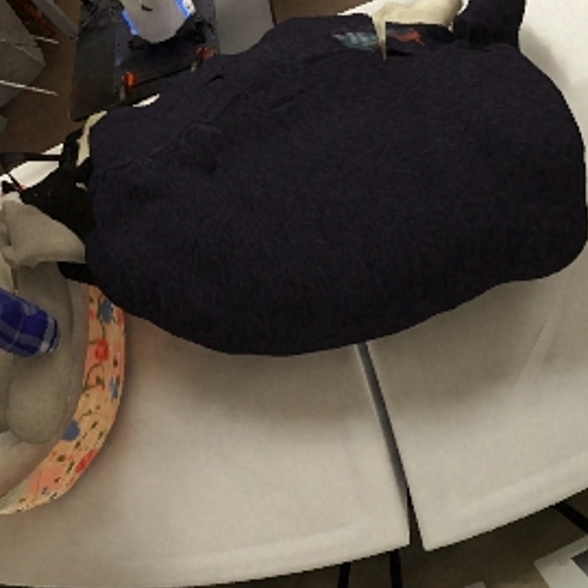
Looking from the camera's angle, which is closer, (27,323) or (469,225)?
(469,225)

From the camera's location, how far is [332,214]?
363 mm

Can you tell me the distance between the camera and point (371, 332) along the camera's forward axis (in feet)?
1.359

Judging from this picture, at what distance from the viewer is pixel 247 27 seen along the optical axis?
41.85 inches

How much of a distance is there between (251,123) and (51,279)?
26.2 centimetres

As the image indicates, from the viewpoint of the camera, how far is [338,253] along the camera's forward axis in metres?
0.365

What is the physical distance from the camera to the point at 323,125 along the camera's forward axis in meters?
0.375

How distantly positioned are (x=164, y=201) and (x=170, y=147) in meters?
0.049

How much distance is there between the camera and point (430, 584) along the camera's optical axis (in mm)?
661

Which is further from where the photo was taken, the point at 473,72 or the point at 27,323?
the point at 27,323

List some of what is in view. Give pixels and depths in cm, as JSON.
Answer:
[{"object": "dark navy clothing", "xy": [286, 133], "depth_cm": 38.2}]

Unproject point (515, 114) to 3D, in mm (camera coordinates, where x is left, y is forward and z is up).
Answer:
(-174, 331, 126)

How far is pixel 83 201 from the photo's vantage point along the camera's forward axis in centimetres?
49.1

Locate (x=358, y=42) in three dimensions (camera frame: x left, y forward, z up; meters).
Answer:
(-0.064, 0.390, 0.218)

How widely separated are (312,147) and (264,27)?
0.861 m

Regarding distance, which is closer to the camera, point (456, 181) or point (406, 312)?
point (456, 181)

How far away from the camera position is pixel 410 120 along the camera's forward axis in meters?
0.368

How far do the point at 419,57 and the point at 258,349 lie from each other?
11.48 inches
